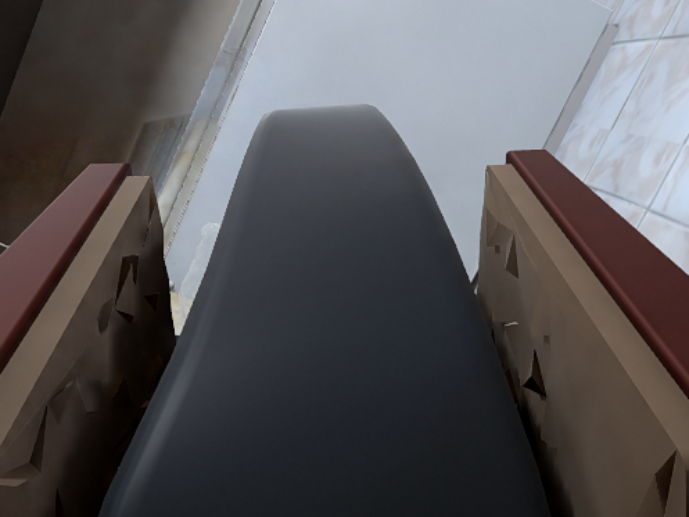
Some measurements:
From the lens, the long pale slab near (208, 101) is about 114.1 centimetres away.
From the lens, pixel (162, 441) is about 3.9 centimetres away.
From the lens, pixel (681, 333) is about 3.9 centimetres away.
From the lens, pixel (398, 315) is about 4.8 centimetres away.
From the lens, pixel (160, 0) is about 173.2 centimetres away.
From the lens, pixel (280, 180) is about 7.0 centimetres away.
